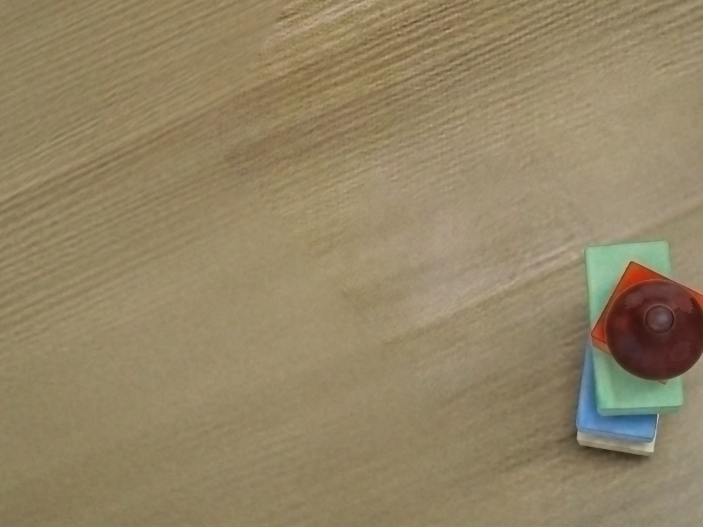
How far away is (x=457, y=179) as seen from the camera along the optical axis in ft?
2.014

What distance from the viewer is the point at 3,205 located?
2.130 feet

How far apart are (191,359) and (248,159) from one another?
0.295 ft

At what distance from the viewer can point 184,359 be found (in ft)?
2.039

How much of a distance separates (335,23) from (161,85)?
3.25 inches

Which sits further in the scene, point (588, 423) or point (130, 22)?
point (130, 22)

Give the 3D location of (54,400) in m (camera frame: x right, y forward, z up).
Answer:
(-0.128, 0.629, -0.059)

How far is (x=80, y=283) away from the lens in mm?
636

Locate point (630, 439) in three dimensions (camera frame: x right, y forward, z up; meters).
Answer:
(0.105, 0.544, -0.066)

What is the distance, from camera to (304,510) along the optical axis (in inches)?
23.66

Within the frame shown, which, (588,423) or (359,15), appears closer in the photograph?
(588,423)

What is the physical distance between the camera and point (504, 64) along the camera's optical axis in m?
0.619

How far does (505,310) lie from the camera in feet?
1.970

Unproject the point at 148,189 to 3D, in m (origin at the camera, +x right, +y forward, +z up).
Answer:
(-0.089, 0.638, 0.033)

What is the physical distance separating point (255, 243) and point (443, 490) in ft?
0.434

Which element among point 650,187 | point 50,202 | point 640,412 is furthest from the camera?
point 50,202

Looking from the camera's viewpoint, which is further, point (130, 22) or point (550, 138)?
point (130, 22)

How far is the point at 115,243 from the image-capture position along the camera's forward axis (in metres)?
0.636

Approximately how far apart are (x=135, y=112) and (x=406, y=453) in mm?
194

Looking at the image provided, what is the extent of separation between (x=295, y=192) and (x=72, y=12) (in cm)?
13.6

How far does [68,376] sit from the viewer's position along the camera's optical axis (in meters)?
0.630

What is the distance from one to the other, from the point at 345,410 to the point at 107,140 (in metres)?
0.162

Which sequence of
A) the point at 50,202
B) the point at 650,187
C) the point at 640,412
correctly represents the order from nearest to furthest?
1. the point at 640,412
2. the point at 650,187
3. the point at 50,202
